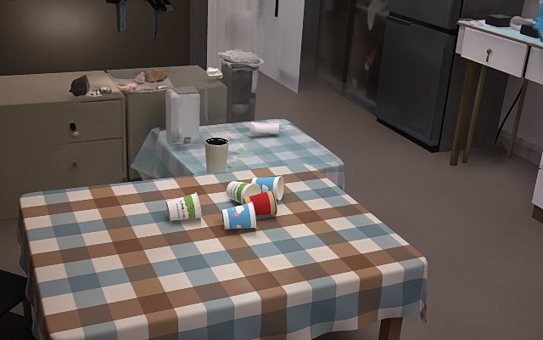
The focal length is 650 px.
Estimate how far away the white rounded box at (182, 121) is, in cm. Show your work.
Real size ≈ 21.2 cm
Edges: (182, 86), (182, 142)
Size in pixels = 142 - 86 = 56 px
Distance from the camera = focal length × real size / size in pixels = 650 × 21.2 / 56 = 246.1 cm
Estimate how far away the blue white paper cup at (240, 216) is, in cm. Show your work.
Real size ≈ 8.4 cm
Edges: (223, 219), (255, 214)
Size in pixels = √((255 - 223)² + (219 - 214)²) = 32 px
Distance from the camera = focal length × real size / size in pixels = 650 × 8.4 / 32 = 170.6 cm
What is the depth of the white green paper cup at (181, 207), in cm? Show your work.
Real size ≈ 8.8 cm
Edges: (167, 211), (200, 204)
Size in pixels = √((200 - 167)² + (211 - 204)²) = 34 px
Distance from the camera = focal length × real size / size in pixels = 650 × 8.8 / 34 = 168.2 cm
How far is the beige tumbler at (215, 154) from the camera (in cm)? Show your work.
Real size ≈ 7.3 cm
Edges: (205, 155), (227, 154)
Size in pixels = √((227 - 205)² + (155 - 154)²) = 22 px
Distance from the camera = focal length × real size / size in pixels = 650 × 7.3 / 22 = 215.7 cm
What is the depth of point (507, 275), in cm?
243.6
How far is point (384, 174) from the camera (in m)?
3.266
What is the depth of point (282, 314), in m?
1.475
